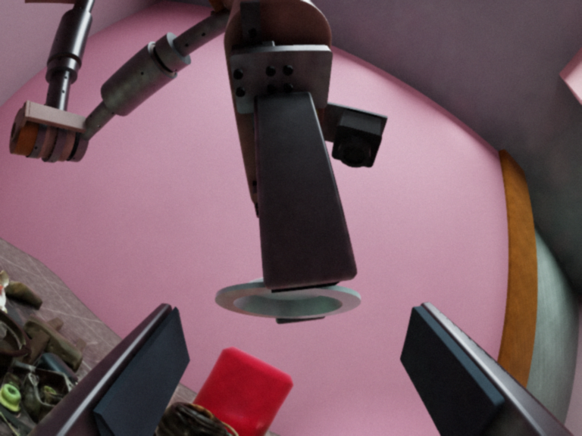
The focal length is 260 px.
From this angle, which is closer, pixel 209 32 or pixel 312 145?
pixel 312 145

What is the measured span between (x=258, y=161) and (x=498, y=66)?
6.482 feet

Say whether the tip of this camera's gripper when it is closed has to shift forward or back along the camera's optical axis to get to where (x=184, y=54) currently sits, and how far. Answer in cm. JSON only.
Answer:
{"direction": "forward", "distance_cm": 16.9}

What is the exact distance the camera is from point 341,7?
1.32m

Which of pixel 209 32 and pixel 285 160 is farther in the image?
pixel 209 32

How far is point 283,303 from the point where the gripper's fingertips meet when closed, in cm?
3.1

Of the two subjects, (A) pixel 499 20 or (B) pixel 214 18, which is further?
(A) pixel 499 20

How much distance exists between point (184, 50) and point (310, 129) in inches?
10.07

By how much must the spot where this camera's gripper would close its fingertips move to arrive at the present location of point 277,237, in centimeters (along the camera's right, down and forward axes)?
(-0.5, -3.2, -0.6)

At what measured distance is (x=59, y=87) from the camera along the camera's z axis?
233 mm

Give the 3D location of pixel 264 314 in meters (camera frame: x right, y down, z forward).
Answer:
(-0.011, 0.040, 0.099)

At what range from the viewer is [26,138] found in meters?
0.18

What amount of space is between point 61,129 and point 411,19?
6.093ft

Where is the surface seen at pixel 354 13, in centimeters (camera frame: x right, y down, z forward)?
(43.2, -140.1, 132.0)

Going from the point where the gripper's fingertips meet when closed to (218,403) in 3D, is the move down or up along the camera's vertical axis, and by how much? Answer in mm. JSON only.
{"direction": "down", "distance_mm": 281}

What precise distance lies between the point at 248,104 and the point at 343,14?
190.2cm

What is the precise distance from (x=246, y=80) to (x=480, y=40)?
1.89m

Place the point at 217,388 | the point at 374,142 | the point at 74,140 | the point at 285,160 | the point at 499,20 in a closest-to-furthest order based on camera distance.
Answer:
1. the point at 285,160
2. the point at 374,142
3. the point at 74,140
4. the point at 217,388
5. the point at 499,20

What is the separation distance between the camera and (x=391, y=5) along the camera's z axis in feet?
3.81

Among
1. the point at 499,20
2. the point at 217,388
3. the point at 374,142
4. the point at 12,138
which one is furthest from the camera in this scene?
the point at 499,20

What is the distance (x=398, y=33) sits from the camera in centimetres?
130.3

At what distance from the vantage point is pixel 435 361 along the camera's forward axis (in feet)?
0.17

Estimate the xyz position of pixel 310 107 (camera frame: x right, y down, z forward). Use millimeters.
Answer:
(7, -41, 89)

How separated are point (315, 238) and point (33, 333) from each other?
0.45 meters

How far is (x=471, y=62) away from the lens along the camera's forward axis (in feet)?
3.88

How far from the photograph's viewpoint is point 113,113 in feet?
0.88

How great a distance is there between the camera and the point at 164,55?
0.22 m
